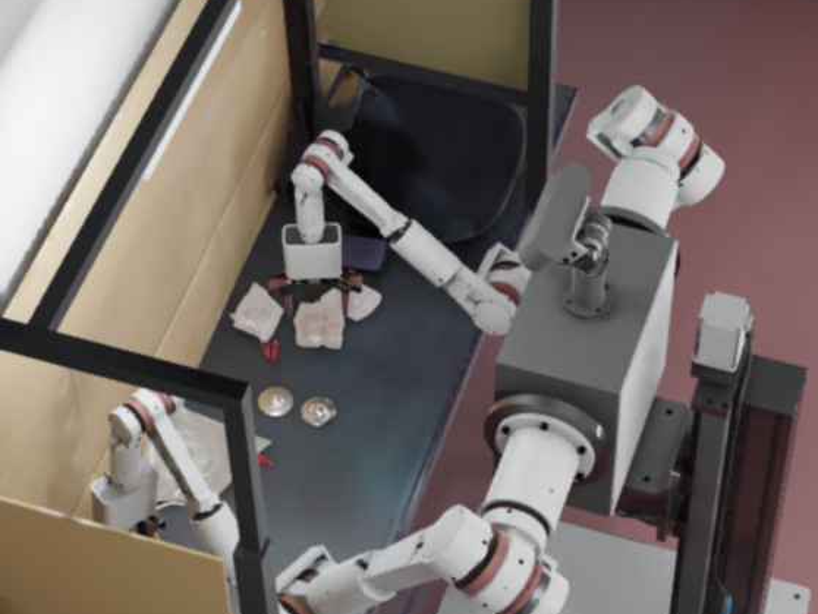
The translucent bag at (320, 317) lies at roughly 3.9 metres from the camera.
